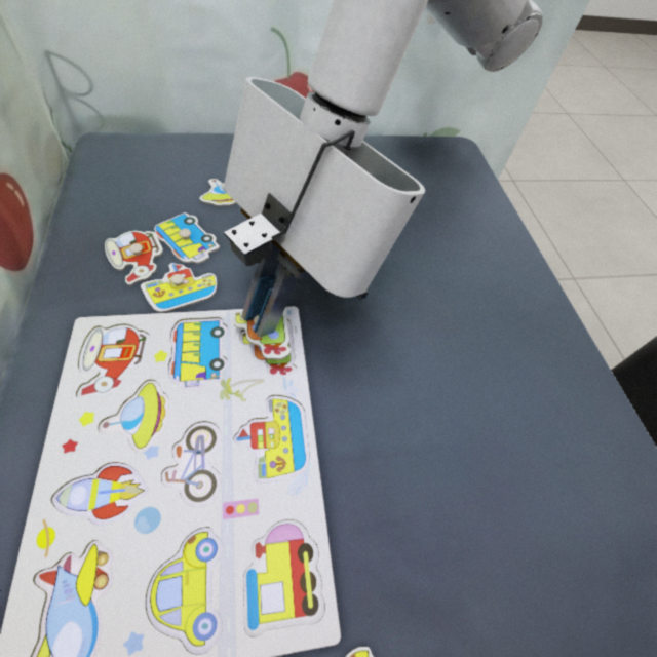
Input: I'd like the distance from the camera to point (x=596, y=481).
Output: 388 millimeters from the camera.
Input: I'd like the distance from the camera to point (x=625, y=382).
Output: 511 millimeters from the camera.
Input: I'd like the distance from the camera to point (x=574, y=460).
Output: 397 millimeters from the camera.
Input: I'd like the distance from the camera to point (x=570, y=436).
Output: 411 millimeters from the camera.
Input: I'd like the distance from the camera to point (x=517, y=491).
Output: 375 millimeters from the camera.
Input: I'd like the distance from the camera to point (x=161, y=646).
Output: 282 millimeters from the camera.
